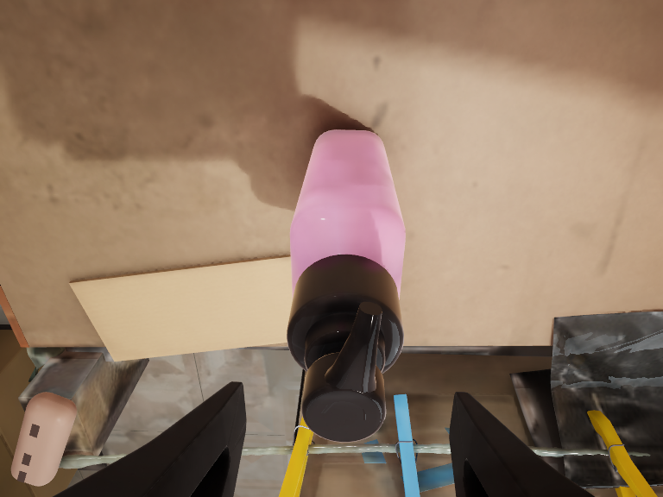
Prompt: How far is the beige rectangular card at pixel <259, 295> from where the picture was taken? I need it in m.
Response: That's 0.293 metres.

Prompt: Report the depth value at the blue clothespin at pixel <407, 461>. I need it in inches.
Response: 12.4 inches or so.

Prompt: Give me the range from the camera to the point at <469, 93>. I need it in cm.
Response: The point at <469, 93> sits about 23.1 centimetres away.

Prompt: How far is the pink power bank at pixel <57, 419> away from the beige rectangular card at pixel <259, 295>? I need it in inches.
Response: Just about 6.0 inches.

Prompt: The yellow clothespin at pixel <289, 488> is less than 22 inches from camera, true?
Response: yep

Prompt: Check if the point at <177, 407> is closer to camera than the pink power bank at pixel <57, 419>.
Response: nope

